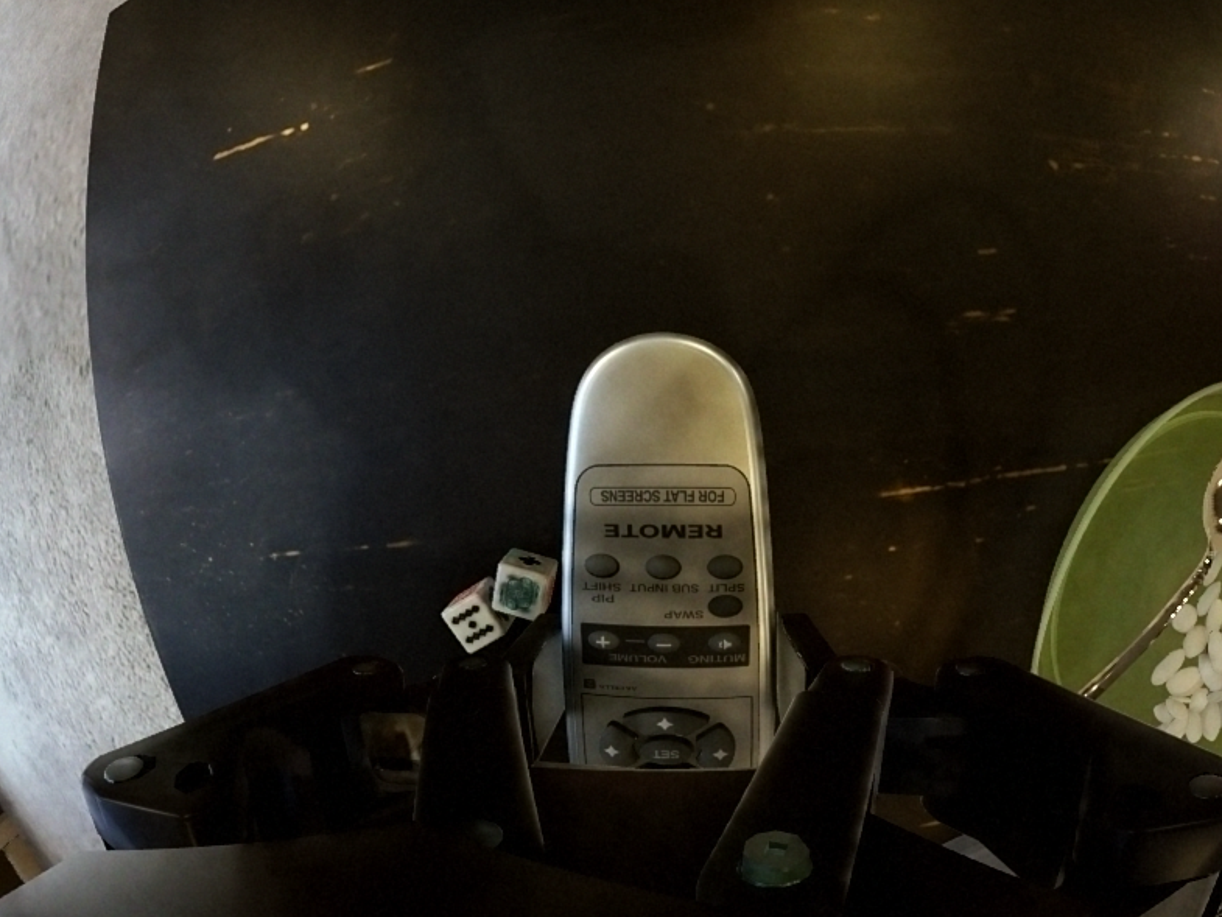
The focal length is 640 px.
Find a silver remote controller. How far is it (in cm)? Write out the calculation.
Location: (659, 654)
Endpoints: (563, 550), (771, 550)
Size in the image = 771 - 563 = 208 px
True size ~ 4.1 cm
Distance from the camera = focal length * true size / size in the image = 640 * 4.1 / 208 = 12.6 cm
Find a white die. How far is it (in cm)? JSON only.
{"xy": [520, 589], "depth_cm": 18.1}
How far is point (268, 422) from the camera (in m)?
0.187
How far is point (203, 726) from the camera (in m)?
0.062
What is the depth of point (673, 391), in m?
0.116
